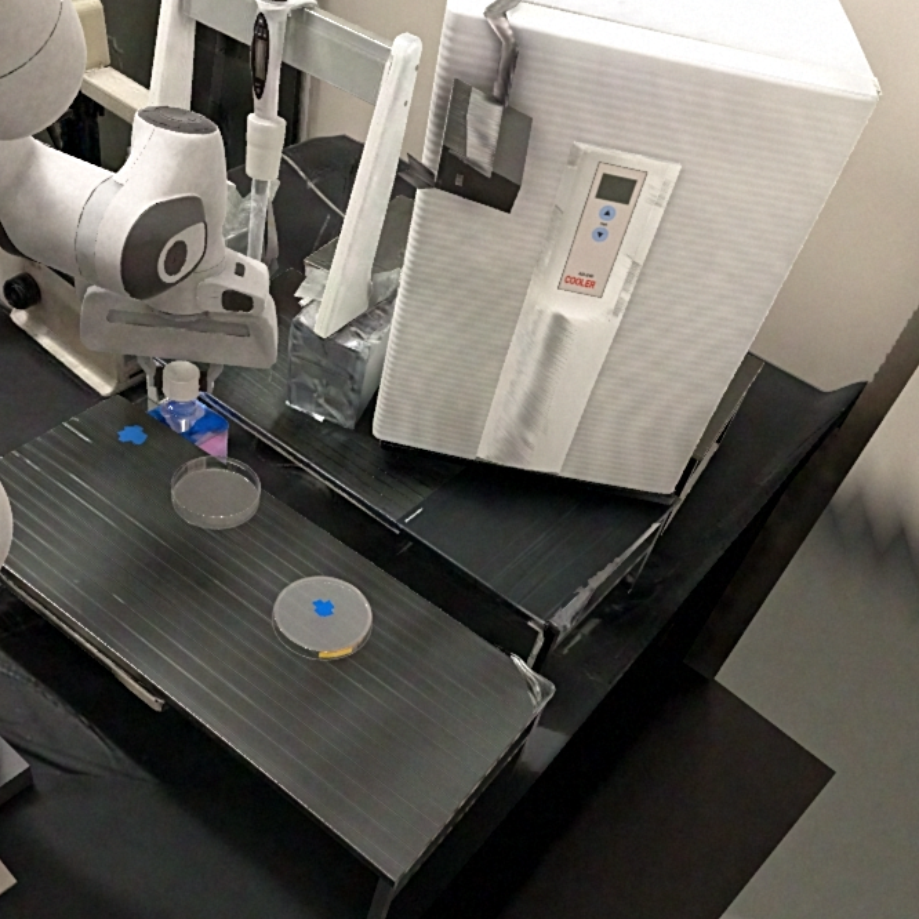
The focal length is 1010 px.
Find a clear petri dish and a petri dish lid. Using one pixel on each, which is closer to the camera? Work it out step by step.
Clear petri dish: at (213, 479), depth: about 105.7 cm
Petri dish lid: at (308, 606), depth: about 95.2 cm
Compare the depths: 95.2 < 105.7
Closer: petri dish lid
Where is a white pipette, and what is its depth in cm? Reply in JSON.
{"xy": [258, 140], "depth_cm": 99.6}
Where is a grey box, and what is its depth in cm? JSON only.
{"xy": [353, 302], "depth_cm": 107.3}
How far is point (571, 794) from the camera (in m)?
1.920
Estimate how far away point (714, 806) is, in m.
1.951
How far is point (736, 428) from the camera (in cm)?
152.3
